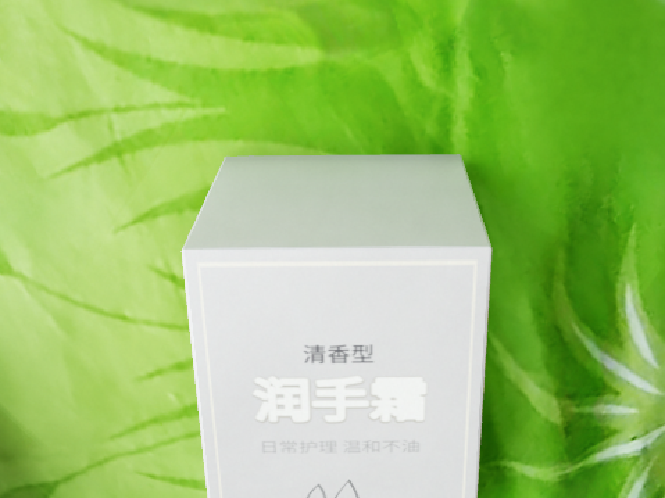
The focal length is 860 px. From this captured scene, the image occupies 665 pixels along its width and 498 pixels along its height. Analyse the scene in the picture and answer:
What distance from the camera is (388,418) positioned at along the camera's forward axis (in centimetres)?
14.9

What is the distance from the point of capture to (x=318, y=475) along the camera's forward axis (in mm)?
154

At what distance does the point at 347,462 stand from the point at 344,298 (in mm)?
33

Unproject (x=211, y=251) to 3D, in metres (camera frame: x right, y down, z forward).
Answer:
(-0.019, 0.000, 0.137)

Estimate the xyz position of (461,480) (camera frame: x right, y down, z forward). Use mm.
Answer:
(23, 42, 154)

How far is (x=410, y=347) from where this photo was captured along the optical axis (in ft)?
0.469

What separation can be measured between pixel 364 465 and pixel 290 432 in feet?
0.048

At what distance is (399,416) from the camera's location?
14.9 centimetres

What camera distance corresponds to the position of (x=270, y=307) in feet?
0.461

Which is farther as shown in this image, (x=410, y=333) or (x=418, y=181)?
(x=418, y=181)

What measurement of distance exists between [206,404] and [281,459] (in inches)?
0.67

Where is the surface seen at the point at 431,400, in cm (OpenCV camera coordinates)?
(1.7, 2.6, 14.7)

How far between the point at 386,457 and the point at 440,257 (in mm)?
40

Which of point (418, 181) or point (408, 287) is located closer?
point (408, 287)

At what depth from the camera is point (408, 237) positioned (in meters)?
0.139

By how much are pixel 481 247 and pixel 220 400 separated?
52mm

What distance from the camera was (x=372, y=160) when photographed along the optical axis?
17.5 centimetres

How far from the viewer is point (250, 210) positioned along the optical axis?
0.495 feet

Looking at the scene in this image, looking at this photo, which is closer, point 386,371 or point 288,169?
point 386,371

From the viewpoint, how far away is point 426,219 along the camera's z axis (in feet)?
0.477

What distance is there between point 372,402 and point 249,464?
0.026 m
